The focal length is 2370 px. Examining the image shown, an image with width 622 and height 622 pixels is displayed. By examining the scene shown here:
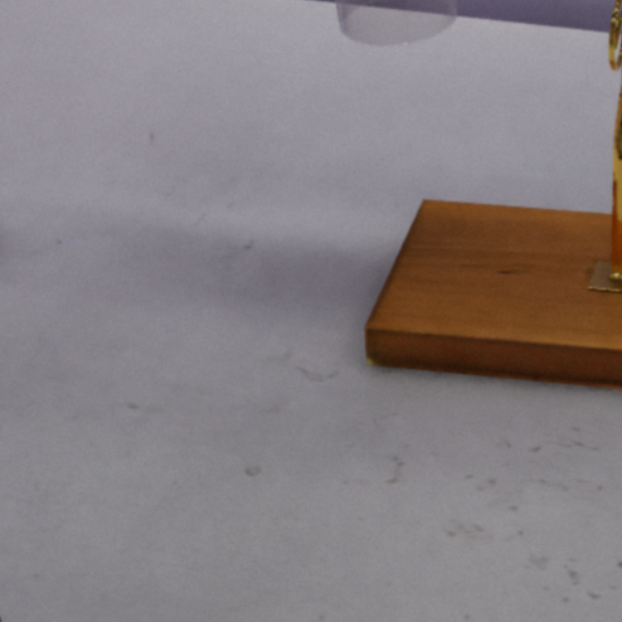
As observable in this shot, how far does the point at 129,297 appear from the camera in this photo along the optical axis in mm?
1140

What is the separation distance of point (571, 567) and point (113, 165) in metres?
0.42

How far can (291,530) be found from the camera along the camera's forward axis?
0.97 meters

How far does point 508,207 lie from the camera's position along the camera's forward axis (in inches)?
45.29

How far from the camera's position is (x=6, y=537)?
98.2 cm

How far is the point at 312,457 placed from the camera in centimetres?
101.8

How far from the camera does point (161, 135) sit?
1284 millimetres

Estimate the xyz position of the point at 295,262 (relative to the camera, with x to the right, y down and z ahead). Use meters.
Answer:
(-0.008, -0.024, 1.159)

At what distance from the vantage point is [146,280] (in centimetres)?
115.3

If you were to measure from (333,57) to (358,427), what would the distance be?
0.38 meters

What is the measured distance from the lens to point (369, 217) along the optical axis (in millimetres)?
1193

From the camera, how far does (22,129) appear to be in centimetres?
130.0

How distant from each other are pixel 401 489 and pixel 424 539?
0.119 ft

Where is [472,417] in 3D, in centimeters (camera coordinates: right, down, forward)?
(7.1, 4.6, 103.6)

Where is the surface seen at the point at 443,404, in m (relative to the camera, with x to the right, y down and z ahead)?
(0.059, 0.041, 1.046)
